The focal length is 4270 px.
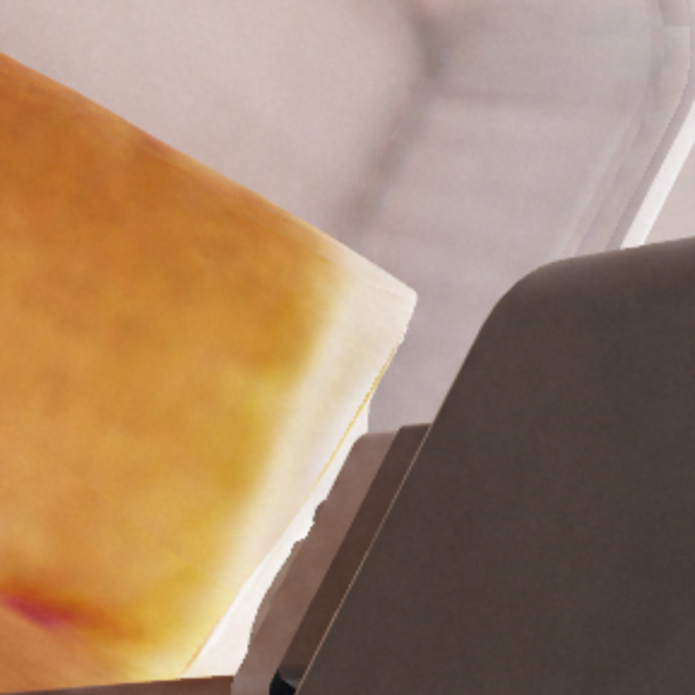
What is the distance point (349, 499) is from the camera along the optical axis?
34.0 centimetres

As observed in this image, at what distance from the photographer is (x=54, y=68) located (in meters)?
0.46

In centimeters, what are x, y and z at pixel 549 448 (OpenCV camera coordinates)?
(1.5, 0.7, 31.4)

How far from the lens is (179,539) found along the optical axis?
1.322 feet

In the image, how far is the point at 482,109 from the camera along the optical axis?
49.2 cm

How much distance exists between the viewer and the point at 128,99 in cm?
46.9

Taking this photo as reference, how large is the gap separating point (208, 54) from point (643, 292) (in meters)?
0.17

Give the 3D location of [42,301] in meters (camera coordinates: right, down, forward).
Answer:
(-0.028, -0.004, 0.397)

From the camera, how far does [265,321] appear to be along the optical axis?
40.4 centimetres

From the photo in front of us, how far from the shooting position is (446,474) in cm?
32.4

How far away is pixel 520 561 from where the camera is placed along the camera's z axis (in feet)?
1.01

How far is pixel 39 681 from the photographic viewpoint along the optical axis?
1.437ft

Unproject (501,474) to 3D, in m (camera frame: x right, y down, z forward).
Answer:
(0.011, 0.009, 0.317)
